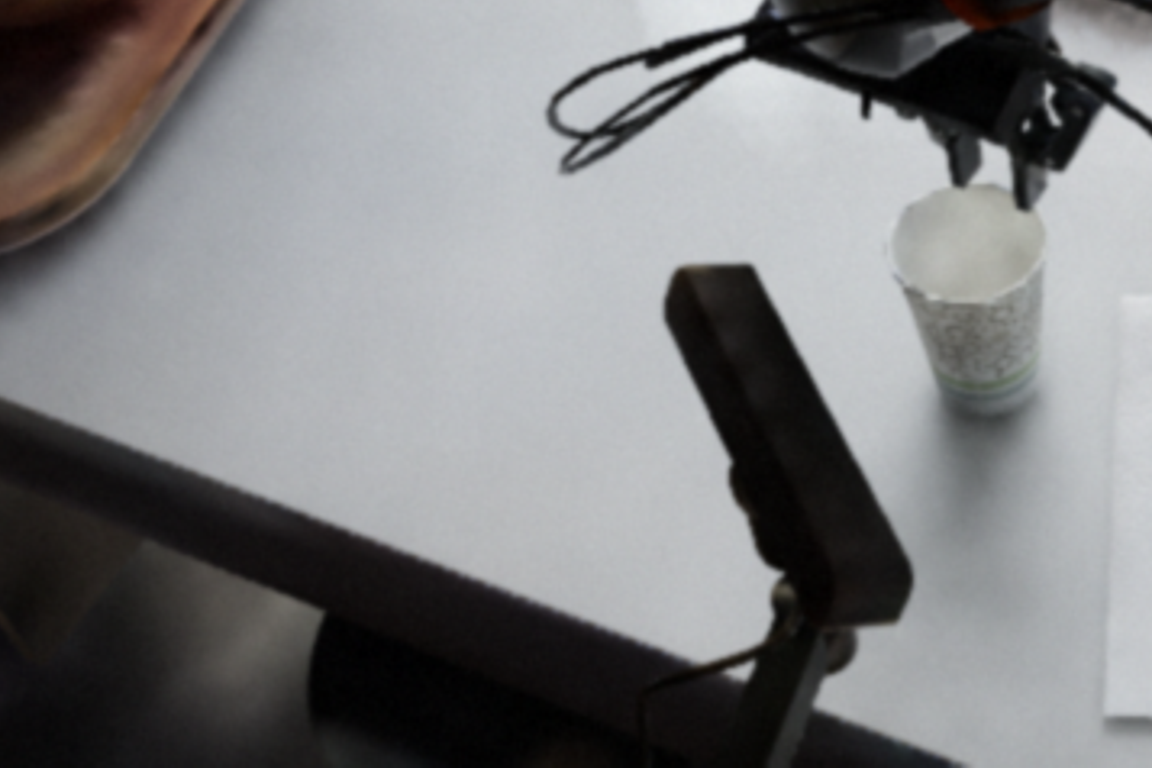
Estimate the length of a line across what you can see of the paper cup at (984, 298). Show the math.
Real size ≈ 7.3 cm
Endpoints: (906, 298), (1041, 298)
Size in the image = 1041 − 906 = 135 px
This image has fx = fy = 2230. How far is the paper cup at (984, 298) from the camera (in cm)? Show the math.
Depth = focal length × real size ÷ size in the image = 2230 × 7.3 ÷ 135 = 120.6 cm
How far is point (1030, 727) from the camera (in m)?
1.126
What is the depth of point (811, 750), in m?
1.196
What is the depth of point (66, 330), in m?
1.455
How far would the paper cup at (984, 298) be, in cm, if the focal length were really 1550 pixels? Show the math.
Depth = focal length × real size ÷ size in the image = 1550 × 7.3 ÷ 135 = 83.8 cm
